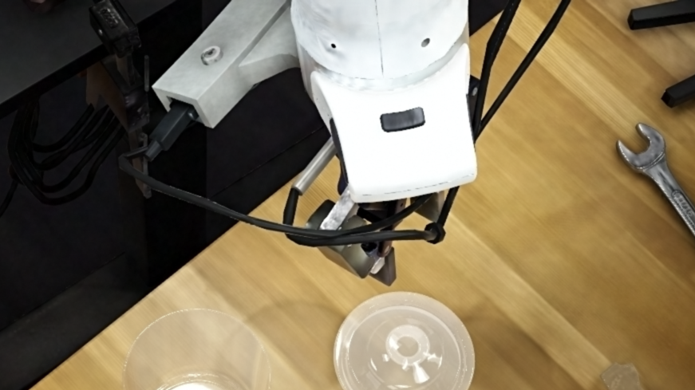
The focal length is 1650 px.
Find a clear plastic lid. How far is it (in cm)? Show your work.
Pixel: (431, 373)
Edge pixels: (333, 358), (474, 358)
Size in the image = 474 - 333 = 141 px
Real size: about 9.3 cm
Depth = focal length * real size / size in the image = 1650 * 9.3 / 141 = 108.8 cm
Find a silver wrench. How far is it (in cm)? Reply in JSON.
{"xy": [673, 191], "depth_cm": 115.3}
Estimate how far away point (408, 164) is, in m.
0.80
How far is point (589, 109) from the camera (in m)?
1.19
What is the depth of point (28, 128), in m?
1.25
